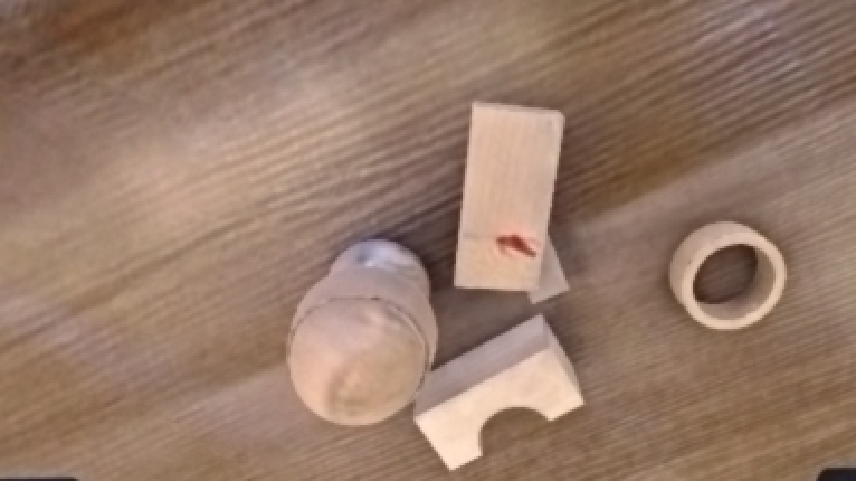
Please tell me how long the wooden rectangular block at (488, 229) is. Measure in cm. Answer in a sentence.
The overall length of the wooden rectangular block at (488, 229) works out to 6.1 cm.
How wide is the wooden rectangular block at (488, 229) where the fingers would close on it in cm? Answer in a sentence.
The wooden rectangular block at (488, 229) is approximately 2.9 cm in width.
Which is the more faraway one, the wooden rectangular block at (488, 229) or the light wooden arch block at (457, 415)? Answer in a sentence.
Between the wooden rectangular block at (488, 229) and the light wooden arch block at (457, 415), the object deeper in the scene is the light wooden arch block.
